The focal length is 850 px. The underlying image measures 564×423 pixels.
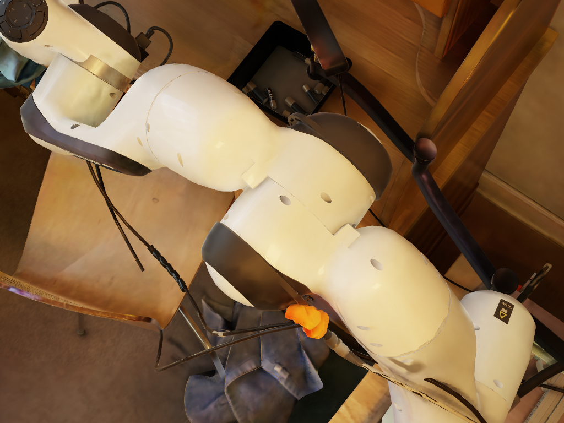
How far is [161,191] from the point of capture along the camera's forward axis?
1902 mm

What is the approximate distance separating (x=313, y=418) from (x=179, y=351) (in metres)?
0.385

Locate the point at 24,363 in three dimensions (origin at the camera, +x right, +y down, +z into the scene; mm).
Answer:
(-665, 392, 2188)

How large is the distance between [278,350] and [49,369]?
0.627m

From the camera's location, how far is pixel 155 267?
6.061 ft

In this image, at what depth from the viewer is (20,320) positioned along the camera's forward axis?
2.233 meters

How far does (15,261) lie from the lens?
2.298 m

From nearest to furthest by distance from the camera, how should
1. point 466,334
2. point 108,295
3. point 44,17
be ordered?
point 466,334 → point 44,17 → point 108,295

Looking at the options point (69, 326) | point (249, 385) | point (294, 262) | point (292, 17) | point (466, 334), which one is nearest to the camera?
point (294, 262)

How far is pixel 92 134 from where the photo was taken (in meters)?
0.959

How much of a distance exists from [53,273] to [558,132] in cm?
118.1

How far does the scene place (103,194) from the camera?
1194mm

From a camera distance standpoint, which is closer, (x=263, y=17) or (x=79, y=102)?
(x=79, y=102)

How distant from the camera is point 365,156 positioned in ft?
2.684

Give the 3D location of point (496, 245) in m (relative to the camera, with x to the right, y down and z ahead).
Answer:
(0.584, 0.092, 2.306)

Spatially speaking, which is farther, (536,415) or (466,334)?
(536,415)

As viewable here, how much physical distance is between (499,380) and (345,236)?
0.948 feet

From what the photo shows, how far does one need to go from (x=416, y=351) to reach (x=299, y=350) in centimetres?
117.7

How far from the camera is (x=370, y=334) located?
821 mm

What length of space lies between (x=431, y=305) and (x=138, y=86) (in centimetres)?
37.9

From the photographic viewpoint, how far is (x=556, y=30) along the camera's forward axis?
169.7 centimetres

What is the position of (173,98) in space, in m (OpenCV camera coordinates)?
(-0.108, -0.112, 0.840)

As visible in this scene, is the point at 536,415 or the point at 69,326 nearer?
the point at 536,415
